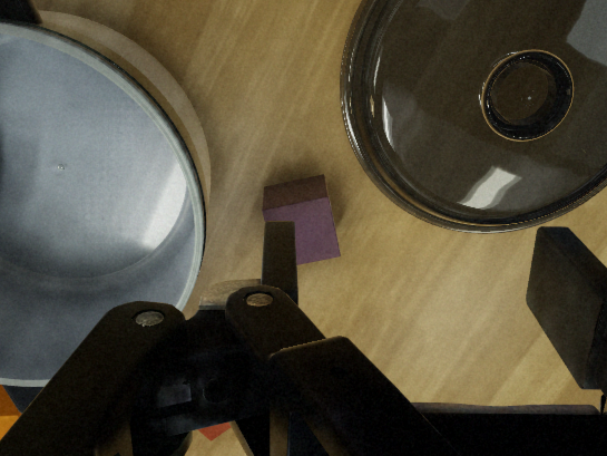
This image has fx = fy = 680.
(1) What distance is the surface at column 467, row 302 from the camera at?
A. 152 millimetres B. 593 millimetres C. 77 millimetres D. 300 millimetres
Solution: D
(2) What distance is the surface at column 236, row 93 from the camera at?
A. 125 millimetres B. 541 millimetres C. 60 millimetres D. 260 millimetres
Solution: D
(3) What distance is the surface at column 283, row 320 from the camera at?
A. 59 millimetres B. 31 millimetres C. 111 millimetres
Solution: C
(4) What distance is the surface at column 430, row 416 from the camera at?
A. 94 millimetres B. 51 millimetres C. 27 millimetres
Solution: A
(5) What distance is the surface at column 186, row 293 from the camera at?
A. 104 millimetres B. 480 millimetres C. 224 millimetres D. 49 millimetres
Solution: C
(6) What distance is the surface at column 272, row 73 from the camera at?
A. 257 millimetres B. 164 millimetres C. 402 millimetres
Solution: A
